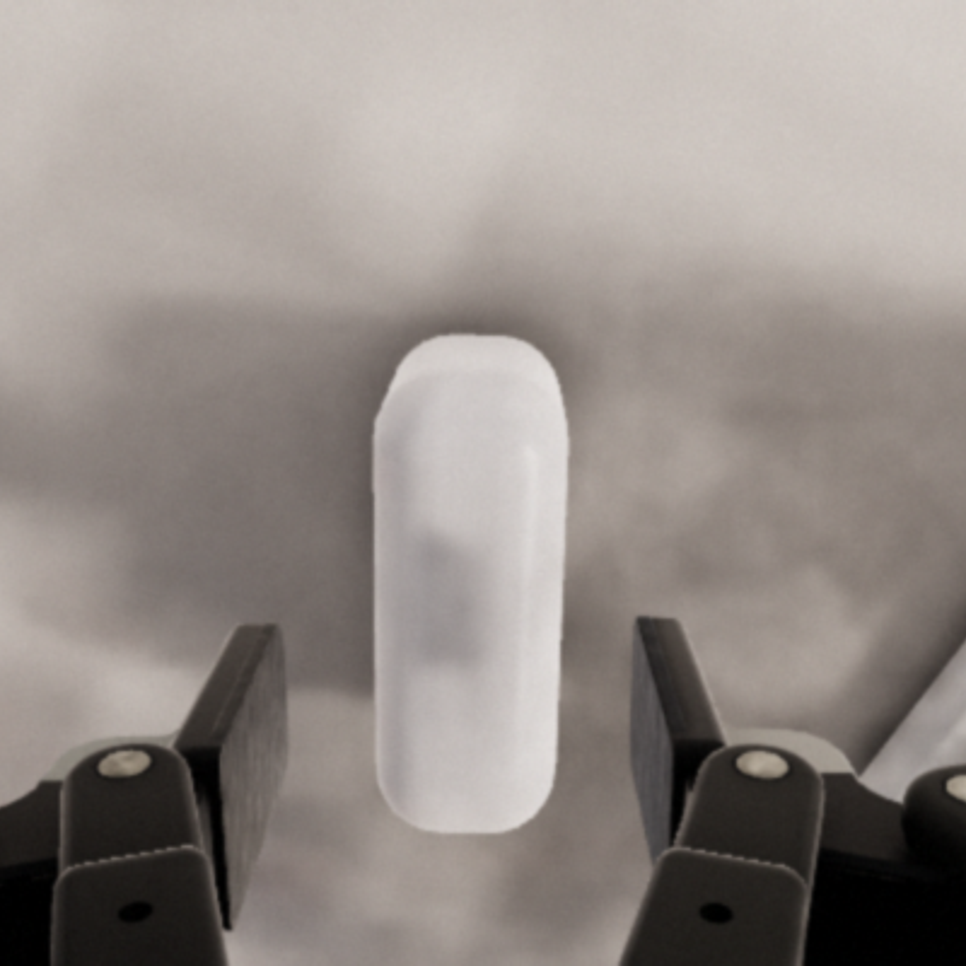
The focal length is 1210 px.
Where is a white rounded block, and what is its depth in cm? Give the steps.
Pixel: (493, 626)
Opposite edges: (470, 336), (470, 833)
Size in the image = 833 - 336 = 497 px
Physical size ≈ 8.0 cm
Depth = focal length * physical size / size in the image = 1210 * 8.0 / 497 = 19.5 cm
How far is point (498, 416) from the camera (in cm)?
17.6
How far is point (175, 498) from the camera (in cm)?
23.3
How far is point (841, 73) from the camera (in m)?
0.21
